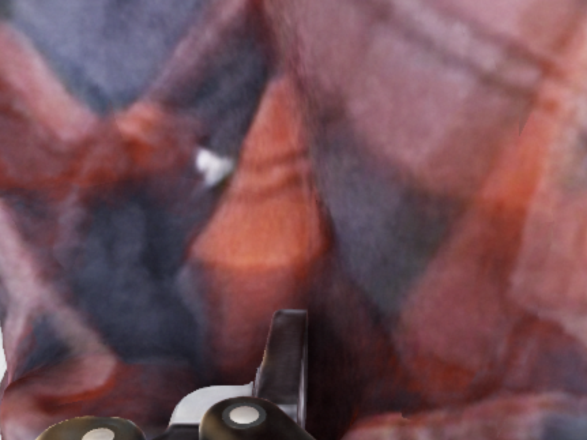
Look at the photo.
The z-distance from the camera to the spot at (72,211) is 17 centimeters.
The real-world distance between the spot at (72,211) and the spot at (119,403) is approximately 5 centimeters.
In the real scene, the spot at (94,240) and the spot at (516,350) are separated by 10 centimeters, point to point.
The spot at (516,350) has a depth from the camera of 11 centimeters.
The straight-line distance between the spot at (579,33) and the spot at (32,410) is 11 centimeters.
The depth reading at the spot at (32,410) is 14 centimeters.
